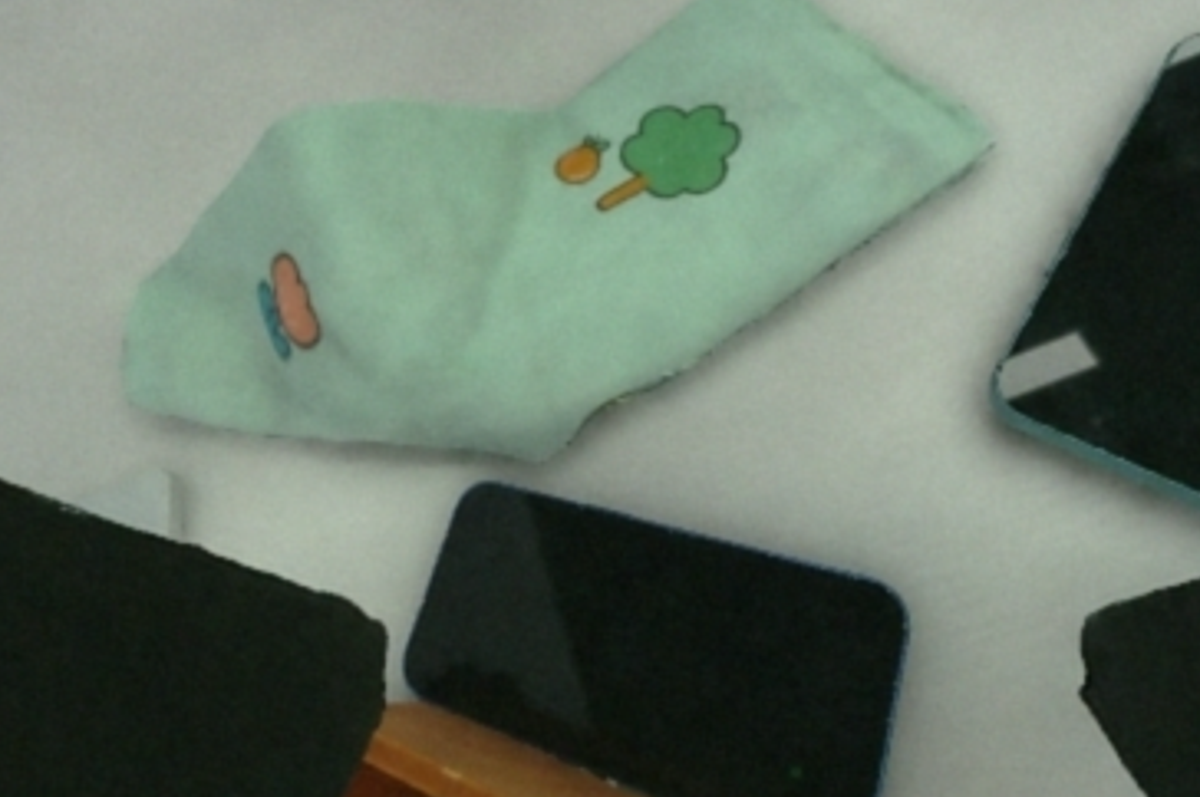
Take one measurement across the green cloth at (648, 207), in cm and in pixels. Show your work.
Real span ≈ 35.4 cm
Endpoints: (125, 385), (958, 102)
Span in pixels = √((958 - 125)² + (385 - 102)²) = 880 px
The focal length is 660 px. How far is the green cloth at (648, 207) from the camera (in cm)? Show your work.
Distance = focal length × real span / span in pixels = 660 × 35.4 / 880 = 26.6 cm
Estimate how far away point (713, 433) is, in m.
0.221
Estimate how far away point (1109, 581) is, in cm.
17.3
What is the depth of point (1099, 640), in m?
0.079
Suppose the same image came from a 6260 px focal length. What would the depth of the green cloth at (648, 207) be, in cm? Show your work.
Distance = focal length × real span / span in pixels = 6260 × 35.4 / 880 = 251.8 cm
